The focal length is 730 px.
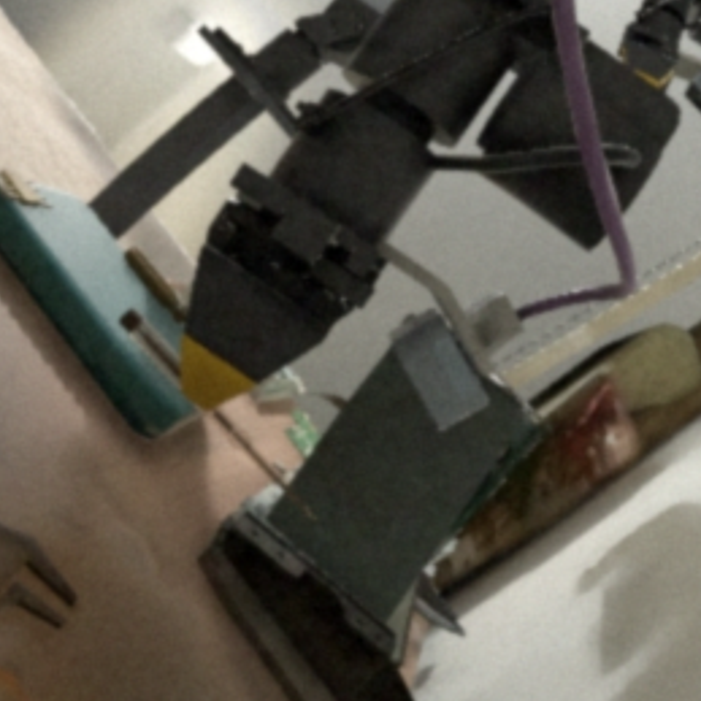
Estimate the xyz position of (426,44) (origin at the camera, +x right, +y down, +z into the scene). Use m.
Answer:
(0.031, -0.119, 0.267)

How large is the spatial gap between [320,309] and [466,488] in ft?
0.576

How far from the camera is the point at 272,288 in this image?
285mm

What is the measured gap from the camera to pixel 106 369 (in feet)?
1.329

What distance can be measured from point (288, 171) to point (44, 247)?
200mm

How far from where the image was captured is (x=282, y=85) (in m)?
0.763

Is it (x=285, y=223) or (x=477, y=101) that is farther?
(x=477, y=101)

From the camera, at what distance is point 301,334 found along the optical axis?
0.281 m

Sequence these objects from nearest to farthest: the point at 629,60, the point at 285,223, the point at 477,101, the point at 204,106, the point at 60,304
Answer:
the point at 285,223
the point at 477,101
the point at 60,304
the point at 629,60
the point at 204,106

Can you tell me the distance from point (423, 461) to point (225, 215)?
19.7 centimetres

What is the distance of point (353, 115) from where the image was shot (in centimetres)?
27.3

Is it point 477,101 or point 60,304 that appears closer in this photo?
point 477,101

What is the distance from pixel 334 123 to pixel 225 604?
0.826 feet

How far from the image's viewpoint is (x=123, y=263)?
51.5cm

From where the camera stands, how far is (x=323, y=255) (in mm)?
265

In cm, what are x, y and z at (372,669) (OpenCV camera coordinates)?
(1.5, 18.0, 38.6)

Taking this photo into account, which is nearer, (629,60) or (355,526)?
(355,526)

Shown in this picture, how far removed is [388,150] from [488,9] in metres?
0.085

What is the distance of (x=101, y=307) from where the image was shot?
16.49 inches

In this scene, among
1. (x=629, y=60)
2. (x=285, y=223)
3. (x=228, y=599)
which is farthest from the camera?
(x=629, y=60)

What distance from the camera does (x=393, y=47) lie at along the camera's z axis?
10.64 inches

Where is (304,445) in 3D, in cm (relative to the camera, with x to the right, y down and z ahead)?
(-4.6, 9.6, 73.1)

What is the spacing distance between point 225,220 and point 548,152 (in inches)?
5.00
